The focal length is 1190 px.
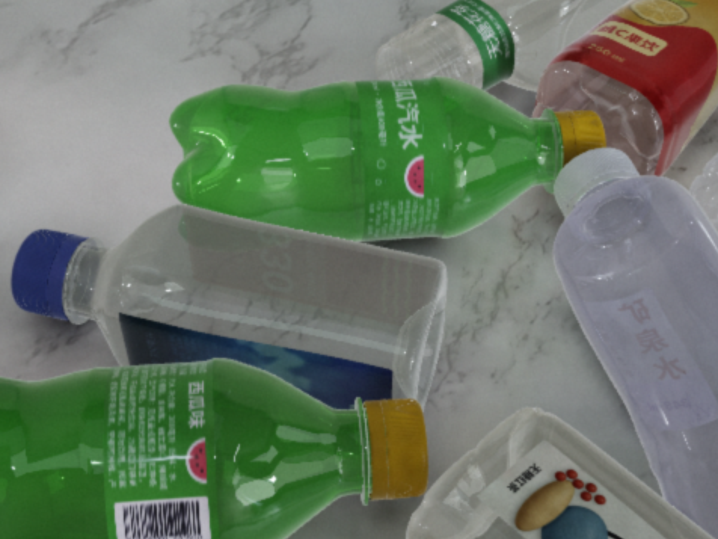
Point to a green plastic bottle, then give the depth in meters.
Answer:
(119,471), 0.331 meters

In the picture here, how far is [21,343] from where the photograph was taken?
1.425 ft

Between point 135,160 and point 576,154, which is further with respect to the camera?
point 135,160

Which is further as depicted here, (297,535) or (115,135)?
(115,135)

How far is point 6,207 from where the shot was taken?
0.482 meters

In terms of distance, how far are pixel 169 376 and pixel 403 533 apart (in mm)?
93

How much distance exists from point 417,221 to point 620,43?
0.383 ft

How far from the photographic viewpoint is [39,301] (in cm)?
41.6

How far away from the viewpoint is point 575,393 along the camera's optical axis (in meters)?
0.419

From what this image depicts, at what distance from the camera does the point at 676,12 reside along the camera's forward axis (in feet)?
1.614

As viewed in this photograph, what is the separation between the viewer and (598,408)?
1.360 feet

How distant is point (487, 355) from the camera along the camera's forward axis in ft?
1.412

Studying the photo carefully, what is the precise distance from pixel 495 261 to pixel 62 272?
0.163 meters

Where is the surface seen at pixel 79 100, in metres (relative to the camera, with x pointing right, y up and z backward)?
(-0.124, 0.075, -0.528)

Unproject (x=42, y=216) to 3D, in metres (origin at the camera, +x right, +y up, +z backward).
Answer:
(-0.126, 0.021, -0.478)

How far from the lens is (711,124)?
1.697 ft

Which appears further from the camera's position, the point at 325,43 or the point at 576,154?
the point at 325,43

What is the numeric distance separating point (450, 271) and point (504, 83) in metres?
0.119
